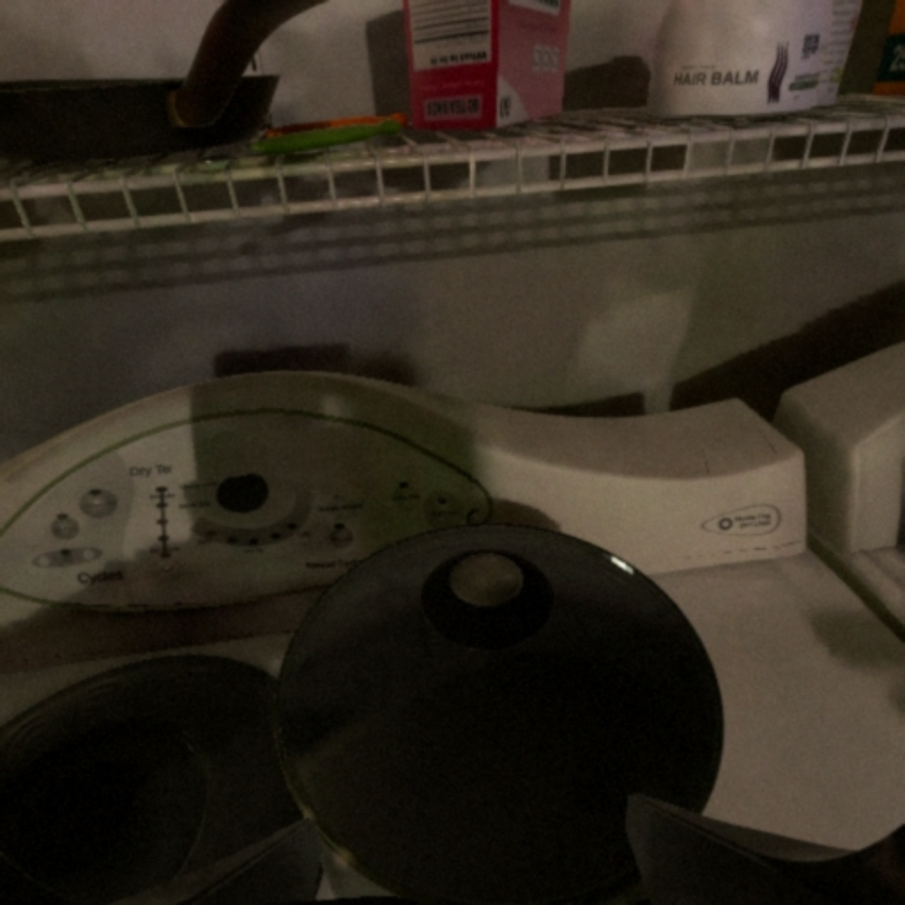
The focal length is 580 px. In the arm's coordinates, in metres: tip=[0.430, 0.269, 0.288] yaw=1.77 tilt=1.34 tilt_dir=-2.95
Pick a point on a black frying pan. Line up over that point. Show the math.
Black frying pan: at (207, 87)
Where the gripper would land: below the picture
Gap right in the picture ≈ -0.101 m
Gap up in the picture ≈ 0.258 m
Picture right, in the arm's axes = (cos(yaw), sin(yaw)) = (cos(1.77), sin(1.77)) = (-0.198, 0.980)
Picture up, in the arm's axes = (-sin(yaw), cos(yaw)) = (-0.980, -0.198)
Move = gap right × picture right + gap up × picture up = -0.101 × (-0.198, 0.980) + 0.258 × (-0.980, -0.198) = (-0.233, -0.150) m
New position = tip + move = (0.430, 0.269) + (-0.233, -0.150) = (0.197, 0.119) m
Distance to move = √((-0.233)² + (-0.150)²) = 0.277 m
Lined up to begin with (within 0.02 m)? 0.277 ≥ 0.02, so no
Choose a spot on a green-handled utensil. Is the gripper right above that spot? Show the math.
Green-handled utensil: at (331, 140)
Where the gripper would land: below the picture
Gap right in the picture ≈ -0.054 m
Gap up in the picture ≈ 0.306 m
Picture right, in the arm's axes = (cos(yaw), sin(yaw)) = (cos(1.77), sin(1.77)) = (-0.198, 0.980)
Picture up, in the arm's axes = (-sin(yaw), cos(yaw)) = (-0.980, -0.198)
Move = gap right × picture right + gap up × picture up = -0.054 × (-0.198, 0.980) + 0.306 × (-0.980, -0.198) = (-0.289, -0.114) m
New position = tip + move = (0.430, 0.269) + (-0.289, -0.114) = (0.141, 0.155) m
Distance to move = √((-0.289)² + (-0.114)²) = 0.311 m
Lined up (within 0.02 m)? 0.311 ≥ 0.02, so no
